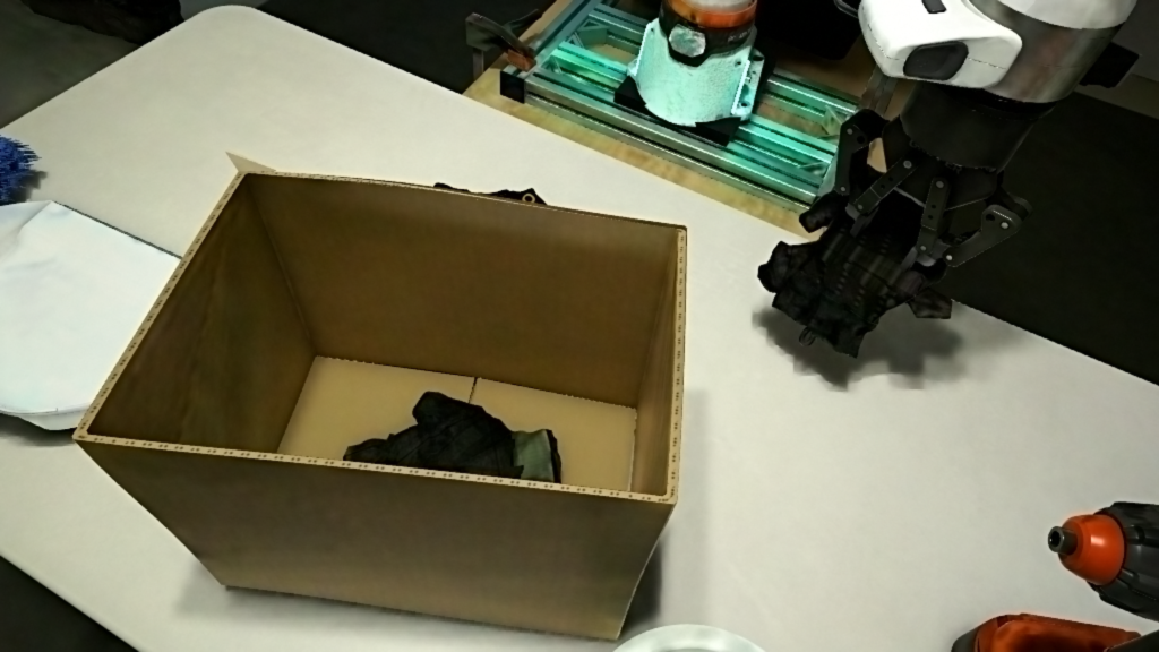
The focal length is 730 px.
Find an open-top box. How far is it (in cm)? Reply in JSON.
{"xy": [288, 248], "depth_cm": 50.7}
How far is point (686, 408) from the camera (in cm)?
62.7
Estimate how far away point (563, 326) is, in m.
0.539
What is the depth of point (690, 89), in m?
0.956
